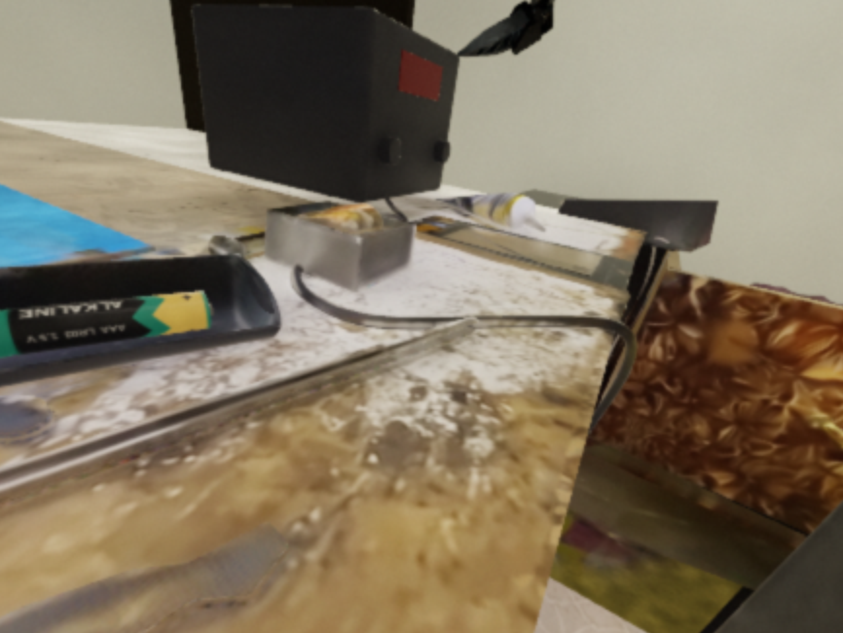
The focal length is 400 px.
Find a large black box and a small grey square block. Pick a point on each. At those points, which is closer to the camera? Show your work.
Large black box: at (372, 86), depth ≈ 30.2 cm
Small grey square block: at (361, 258), depth ≈ 14.5 cm
Comparison: 14.5 < 30.2
Closer to the camera: small grey square block
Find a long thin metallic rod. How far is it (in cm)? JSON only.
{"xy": [47, 476], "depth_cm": 6.4}
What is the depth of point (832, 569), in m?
0.133
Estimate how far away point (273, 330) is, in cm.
10.4
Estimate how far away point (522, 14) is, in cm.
43.5
